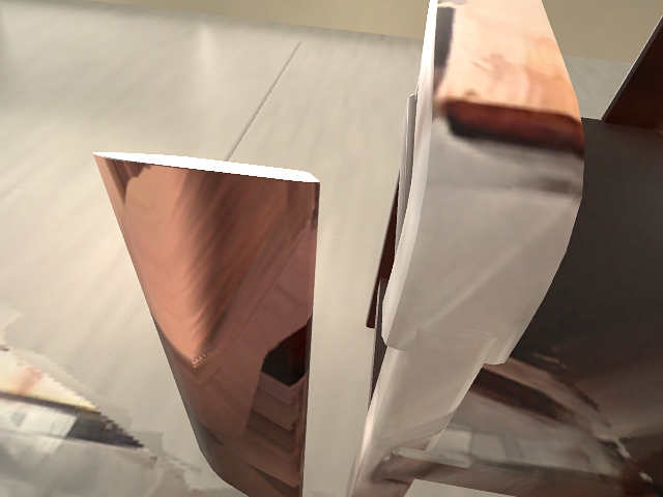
Find the distance between pixel column 541, row 253 and pixel column 281, row 258. Answer in metres.
Answer:
Approx. 0.144 meters
At what distance from the camera does pixel column 541, row 253 appear? Answer in metres.
Answer:
Approx. 0.137 meters
I'm wondering how far pixel column 191, row 344 is from pixel column 563, row 341. Answer in metres.
Answer:
Approx. 0.289 meters
For this image, determine the depth of pixel column 563, row 341. Answer in metres.
Answer:
Approx. 0.288 meters
Pixel column 305, row 303 is how far from the camera? Answer in metres.
Answer:
Approx. 0.269 meters
Pixel column 191, row 344 — depth? Answer in metres.
Answer:
Approx. 0.380 meters
Please report the distance between the lens and pixel column 281, row 258. Answer in metres.
Answer:
Approx. 0.246 meters
Would pixel column 411, row 386 be farther from the viewpoint than pixel column 297, row 236?
Answer:
No
